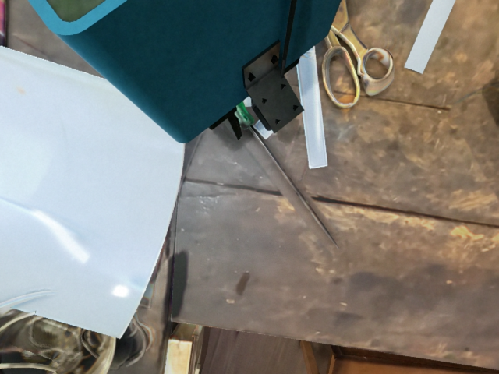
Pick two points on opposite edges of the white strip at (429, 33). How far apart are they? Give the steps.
True span ≈ 2.3 cm
Edge pixels: (420, 29), (438, 37)
Apparent span = √((438 - 420)² + (37 - 29)²) = 20 px
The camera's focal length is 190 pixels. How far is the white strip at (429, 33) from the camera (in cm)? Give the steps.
Distance = focal length · true span / apparent span = 190 · 2.3 / 20 = 21.8 cm
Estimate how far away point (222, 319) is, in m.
0.29
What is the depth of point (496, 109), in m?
0.23
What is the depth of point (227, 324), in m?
0.29
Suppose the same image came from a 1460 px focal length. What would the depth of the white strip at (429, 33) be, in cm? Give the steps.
Distance = focal length · true span / apparent span = 1460 · 2.3 / 20 = 167.9 cm
